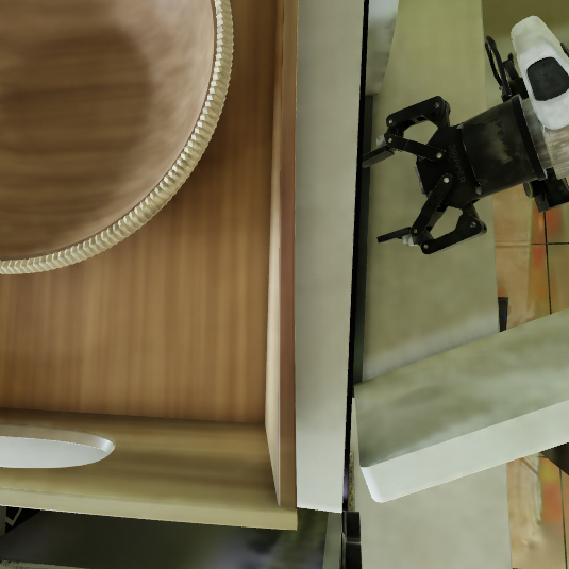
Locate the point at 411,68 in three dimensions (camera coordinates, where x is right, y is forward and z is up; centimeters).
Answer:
(18.2, 55.8, 31.1)

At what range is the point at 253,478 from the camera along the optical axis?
20.7cm

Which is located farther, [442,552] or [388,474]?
[442,552]

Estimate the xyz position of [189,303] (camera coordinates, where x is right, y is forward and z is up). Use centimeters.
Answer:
(-6.2, 26.5, -1.2)

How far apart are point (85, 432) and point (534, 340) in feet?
1.305

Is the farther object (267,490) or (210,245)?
(210,245)

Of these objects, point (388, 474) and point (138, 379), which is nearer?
point (388, 474)

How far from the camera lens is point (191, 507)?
0.630ft

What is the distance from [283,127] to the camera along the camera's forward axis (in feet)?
0.735

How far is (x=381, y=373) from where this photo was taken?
542 mm

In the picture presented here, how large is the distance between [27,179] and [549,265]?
1.547 meters

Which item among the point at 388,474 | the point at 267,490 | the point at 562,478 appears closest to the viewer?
the point at 267,490

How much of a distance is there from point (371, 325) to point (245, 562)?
31.1cm

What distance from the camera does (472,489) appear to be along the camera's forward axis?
20.30 inches

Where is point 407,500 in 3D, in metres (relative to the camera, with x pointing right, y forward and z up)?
(0.161, 0.528, -0.280)

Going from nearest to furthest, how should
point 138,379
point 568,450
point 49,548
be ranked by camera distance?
point 138,379, point 49,548, point 568,450

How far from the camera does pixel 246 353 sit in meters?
0.256

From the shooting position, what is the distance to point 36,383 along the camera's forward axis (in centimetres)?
28.0

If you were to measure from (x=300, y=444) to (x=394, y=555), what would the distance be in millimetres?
392

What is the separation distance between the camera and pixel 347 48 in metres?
0.264

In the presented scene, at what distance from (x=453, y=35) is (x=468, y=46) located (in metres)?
0.027

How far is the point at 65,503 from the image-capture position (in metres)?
0.202

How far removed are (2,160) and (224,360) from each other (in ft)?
0.680
